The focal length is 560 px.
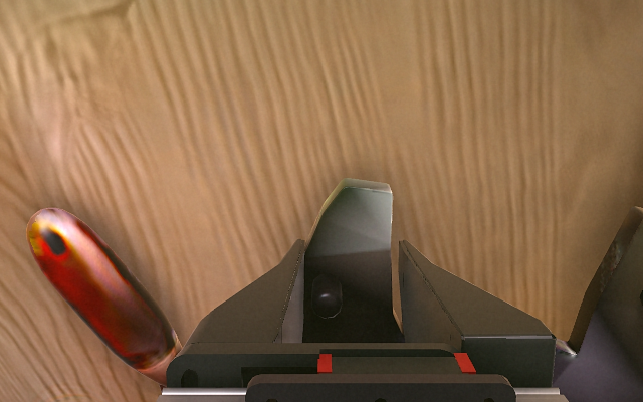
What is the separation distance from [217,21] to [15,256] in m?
0.126

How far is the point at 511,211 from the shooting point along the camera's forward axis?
21.3 centimetres

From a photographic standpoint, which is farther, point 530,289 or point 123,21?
point 530,289

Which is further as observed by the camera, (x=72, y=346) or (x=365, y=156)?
(x=72, y=346)

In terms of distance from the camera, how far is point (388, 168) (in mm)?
204

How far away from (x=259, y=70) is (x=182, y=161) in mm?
44

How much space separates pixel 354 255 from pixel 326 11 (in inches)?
3.12

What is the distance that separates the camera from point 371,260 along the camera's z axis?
0.185 metres

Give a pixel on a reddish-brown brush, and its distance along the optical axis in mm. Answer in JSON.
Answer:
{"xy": [93, 272], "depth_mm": 197}

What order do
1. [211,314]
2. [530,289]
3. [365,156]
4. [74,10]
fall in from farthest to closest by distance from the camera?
1. [530,289]
2. [365,156]
3. [74,10]
4. [211,314]

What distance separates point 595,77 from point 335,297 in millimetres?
115

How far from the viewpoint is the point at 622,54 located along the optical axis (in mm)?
185

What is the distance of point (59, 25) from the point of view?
0.179m

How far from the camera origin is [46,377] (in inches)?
9.93

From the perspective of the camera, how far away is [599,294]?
19.0 centimetres

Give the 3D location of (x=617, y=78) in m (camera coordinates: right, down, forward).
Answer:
(0.100, -0.041, 0.189)

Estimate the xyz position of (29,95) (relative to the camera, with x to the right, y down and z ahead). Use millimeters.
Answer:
(-100, -36, 190)

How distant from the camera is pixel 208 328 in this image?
4.93 inches
